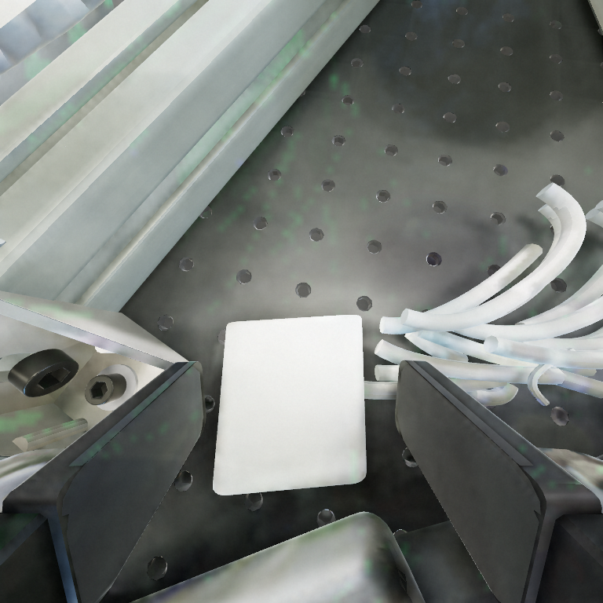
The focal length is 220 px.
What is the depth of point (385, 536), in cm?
4.8
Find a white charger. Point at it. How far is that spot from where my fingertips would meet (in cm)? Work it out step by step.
Where the fingertips would meet: pixel (298, 388), depth ≈ 6.9 cm
White charger: pixel (316, 405), depth ≈ 6.1 cm
Ahead = object depth - fingertip depth = 6.1 - 6.9 = -0.8 cm
Right of the fingertips ≈ 0.5 cm
Down from the fingertips ≈ 0.2 cm
Distance = sqrt(ahead^2 + right^2 + down^2) = sqrt((-0.8)^2 + 0.5^2 + 0.2^2) = 1.0 cm
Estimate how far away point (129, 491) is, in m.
0.037
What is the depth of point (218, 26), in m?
0.066
